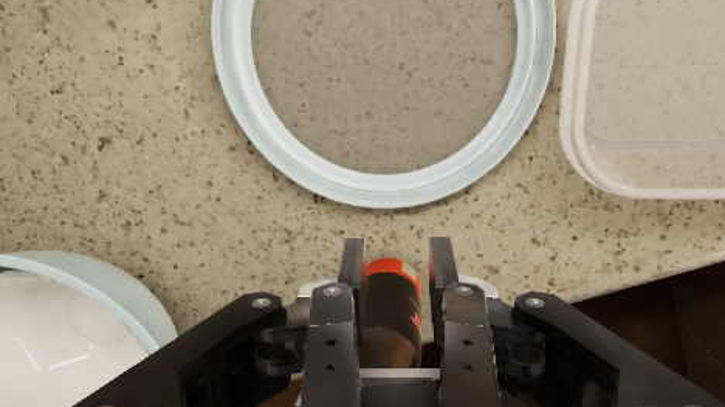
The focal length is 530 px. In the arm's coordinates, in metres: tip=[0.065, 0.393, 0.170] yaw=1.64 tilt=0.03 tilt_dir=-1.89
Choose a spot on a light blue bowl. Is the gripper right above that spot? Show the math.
Light blue bowl: at (85, 280)
Where the gripper would land: (404, 163)
Offset right in the picture ~ -0.172 m
Offset up in the picture ~ -0.049 m
Picture right, in the arm's axes = (cos(yaw), sin(yaw)) = (cos(1.64), sin(1.64)) = (-0.069, 0.998)
Picture up, in the arm's axes = (-sin(yaw), cos(yaw)) = (-0.998, -0.069)
Move = offset right * picture right + offset up * picture up = -0.172 * (-0.069, 0.998) + (-0.049) * (-0.998, -0.069) = (0.061, -0.168) m
New position = tip + move = (0.065, 0.393) + (0.061, -0.168) = (0.126, 0.225) m
Length of the move = sqrt(0.061**2 + (-0.168)**2) = 0.179 m
Lined up (within 0.02 m)? 0.179 >= 0.02, so no
